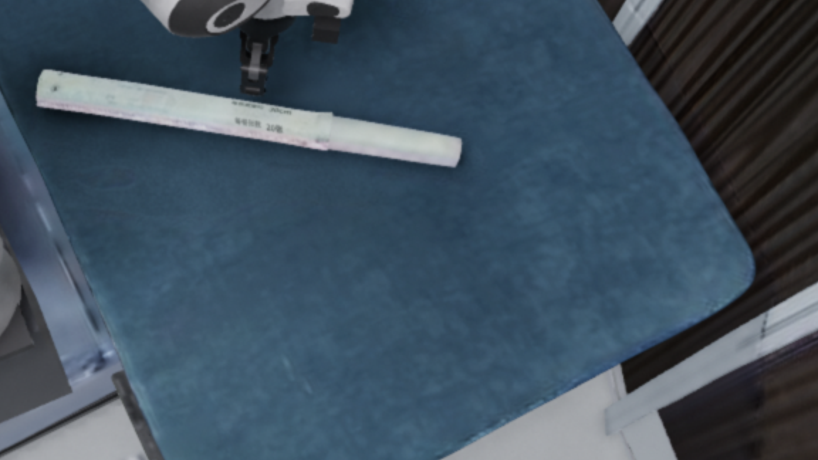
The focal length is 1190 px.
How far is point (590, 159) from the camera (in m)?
1.447
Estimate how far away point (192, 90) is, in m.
1.391
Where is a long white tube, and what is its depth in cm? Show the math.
Position in the image: (280, 128)
Endpoints: (37, 87), (461, 151)
Span in pixels = sqrt((461 - 37)^2 + (151 - 87)^2) = 429 px
True span: about 48.2 cm
Depth = focal length * true span / span in pixels = 1190 * 48.2 / 429 = 133.7 cm
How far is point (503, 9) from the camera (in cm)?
150.9
